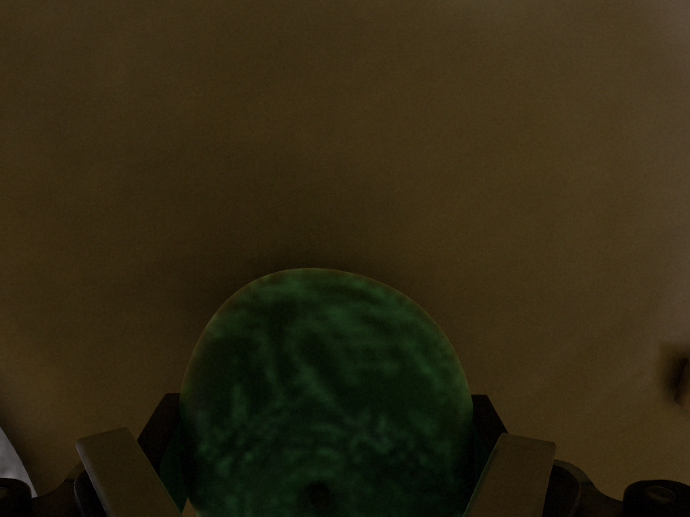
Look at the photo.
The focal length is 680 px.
**Question:** Can you see whether the point at 604,412 or the point at 74,10 is farther from the camera? Return JSON.
**Answer:** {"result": "point at 604,412"}

**Question:** From where this photo was taken, how far away is the point at 242,230 (centimetres)? Return JSON.
**Answer:** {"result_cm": 21.0}

**Question:** Find the distance between the point at 13,278 and the camera. I need it in centimetres. Return JSON.
**Answer:** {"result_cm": 21.2}

**Question:** So how far is the point at 604,412 from the point at 242,230 (centimetres)? Return JSON.
**Answer:** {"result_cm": 13.6}

**Question:** In this picture, how far from the camera is the point at 243,176 (centimetres)? Return JSON.
**Answer:** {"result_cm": 20.7}

**Question:** How far is the point at 257,255 from me, looking through this camera (centimetres)? Return JSON.
**Answer:** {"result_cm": 21.3}

